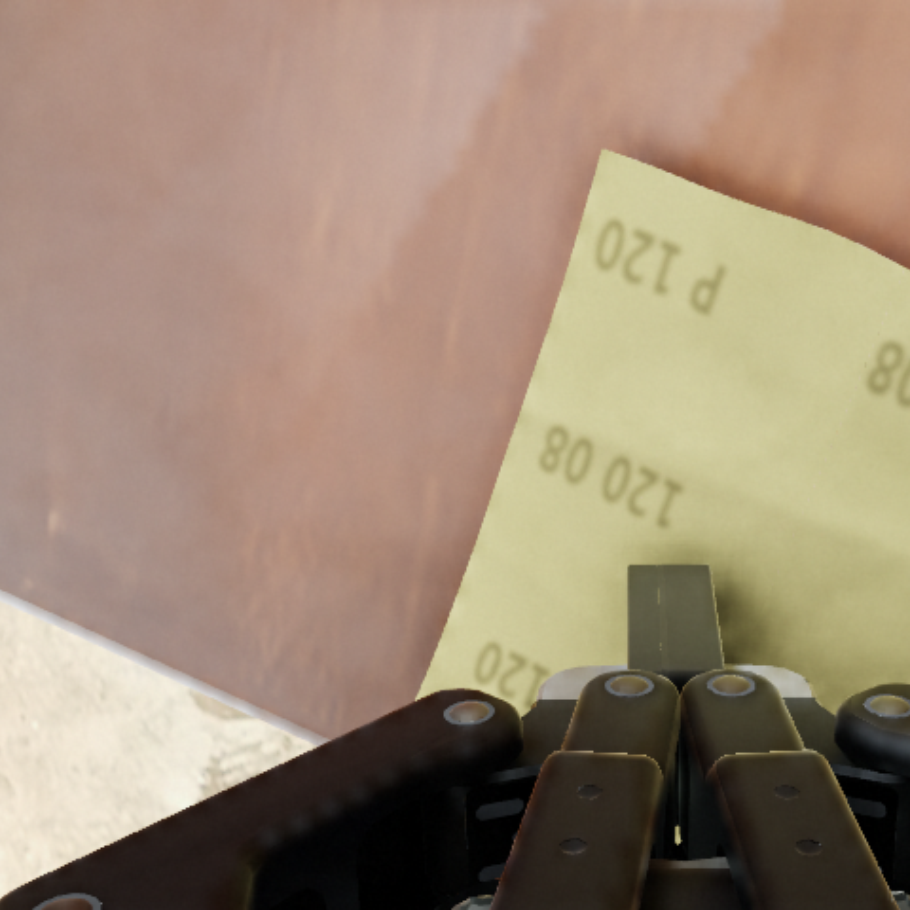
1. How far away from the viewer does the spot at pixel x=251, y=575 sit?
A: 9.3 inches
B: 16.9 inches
A
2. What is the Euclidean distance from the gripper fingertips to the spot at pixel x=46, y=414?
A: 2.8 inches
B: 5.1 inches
B
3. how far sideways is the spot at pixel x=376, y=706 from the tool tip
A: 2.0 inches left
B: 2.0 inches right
A
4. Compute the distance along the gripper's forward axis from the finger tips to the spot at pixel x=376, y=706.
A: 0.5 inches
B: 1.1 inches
B
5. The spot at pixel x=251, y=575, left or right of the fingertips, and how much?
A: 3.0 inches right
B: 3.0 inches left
B
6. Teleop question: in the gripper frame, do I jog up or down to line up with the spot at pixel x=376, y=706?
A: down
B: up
A
